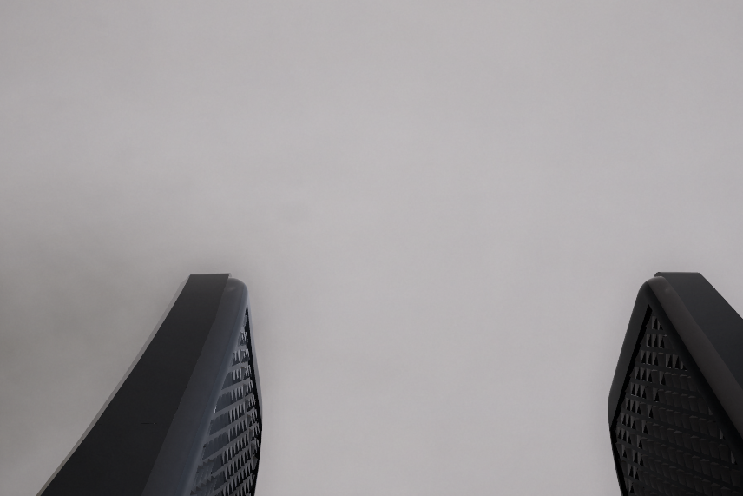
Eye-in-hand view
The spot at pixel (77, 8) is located 6.9 cm from the end effector's fingertips.
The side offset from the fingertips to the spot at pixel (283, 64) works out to 2.0 cm left.
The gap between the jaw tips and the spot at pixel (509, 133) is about 4.6 cm.
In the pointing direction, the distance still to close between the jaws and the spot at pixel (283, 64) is 4.6 cm.
